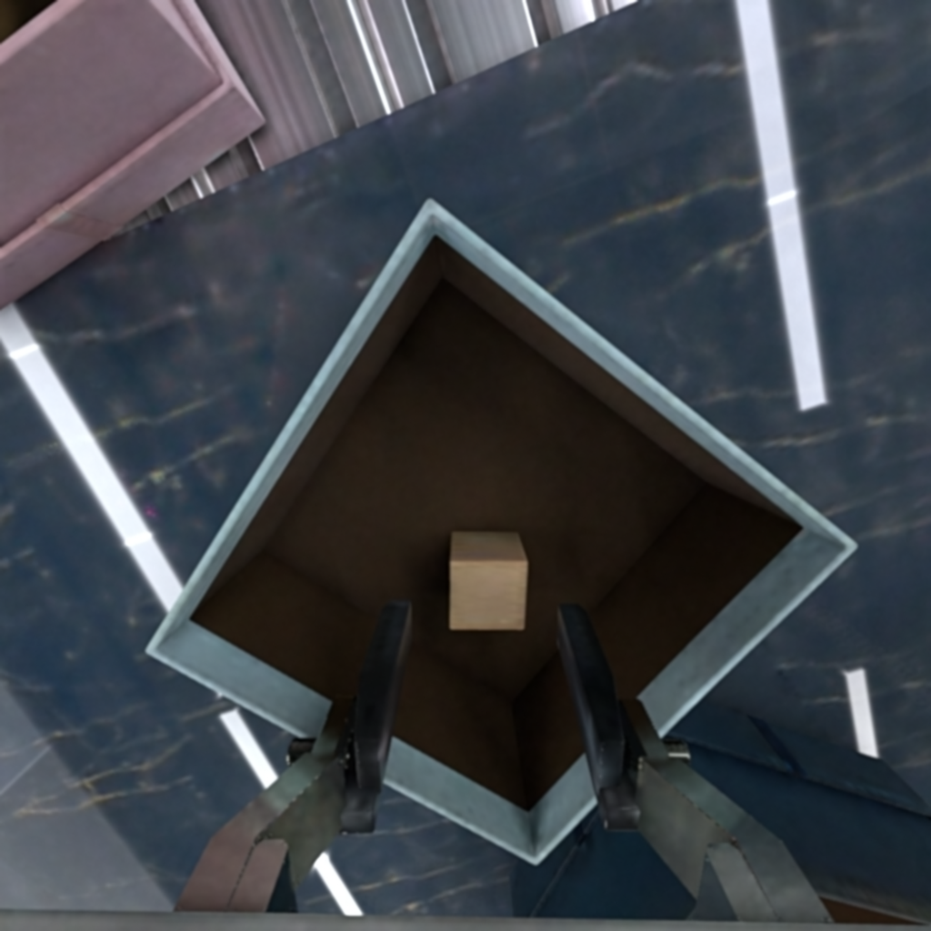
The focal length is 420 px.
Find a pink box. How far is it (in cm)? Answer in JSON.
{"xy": [145, 174], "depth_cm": 14.3}
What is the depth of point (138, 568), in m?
0.201
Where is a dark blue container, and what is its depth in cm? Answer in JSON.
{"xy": [783, 753], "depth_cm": 19.6}
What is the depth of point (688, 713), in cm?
19.8
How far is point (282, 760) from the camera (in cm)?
23.0
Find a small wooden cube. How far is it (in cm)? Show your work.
Location: (481, 577)
Edges: (488, 532), (488, 628)
Size in the image = 628 − 532 = 96 px
Real size ≈ 4.0 cm
Depth = focal length × real size / size in the image = 420 × 4.0 / 96 = 17.5 cm
